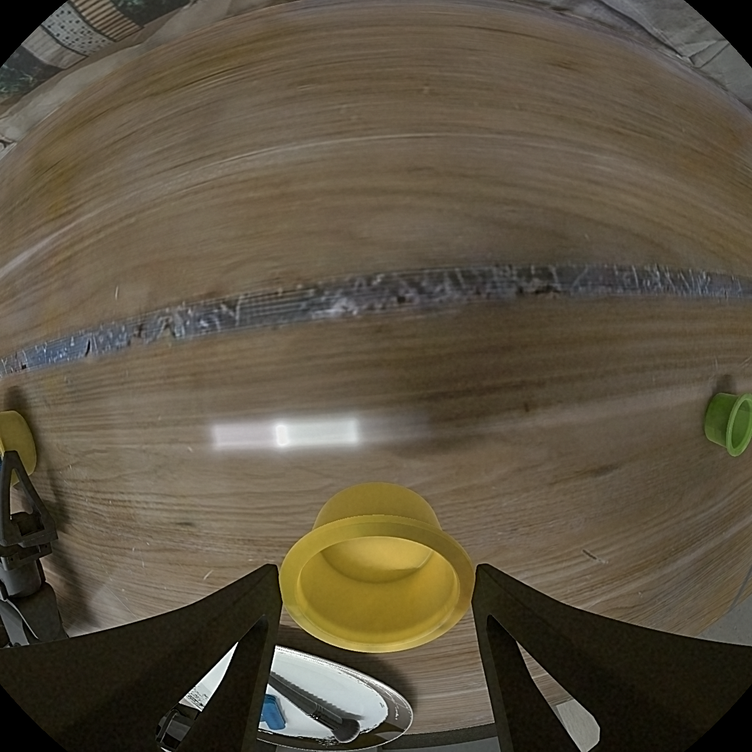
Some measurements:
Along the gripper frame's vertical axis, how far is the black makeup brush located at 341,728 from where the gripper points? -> down: 30.3 centimeters
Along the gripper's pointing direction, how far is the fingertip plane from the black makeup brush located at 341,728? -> approx. 7.8 centimeters
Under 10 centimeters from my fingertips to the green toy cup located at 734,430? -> no
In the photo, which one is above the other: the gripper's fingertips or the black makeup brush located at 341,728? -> the gripper's fingertips
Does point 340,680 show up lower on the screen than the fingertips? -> yes
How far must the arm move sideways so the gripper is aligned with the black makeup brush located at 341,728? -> left: 3.5 centimeters
